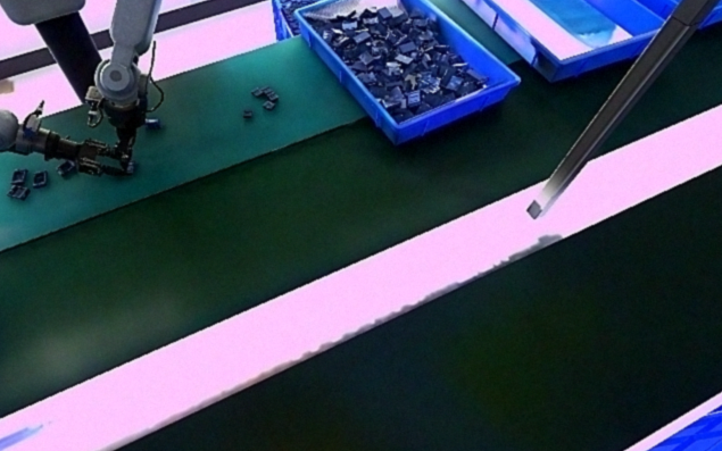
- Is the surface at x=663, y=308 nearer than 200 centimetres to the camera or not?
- Yep.
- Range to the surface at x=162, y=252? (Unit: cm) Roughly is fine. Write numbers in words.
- Ninety-six centimetres.
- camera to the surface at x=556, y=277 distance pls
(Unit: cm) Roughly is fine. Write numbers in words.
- One hundred two centimetres.
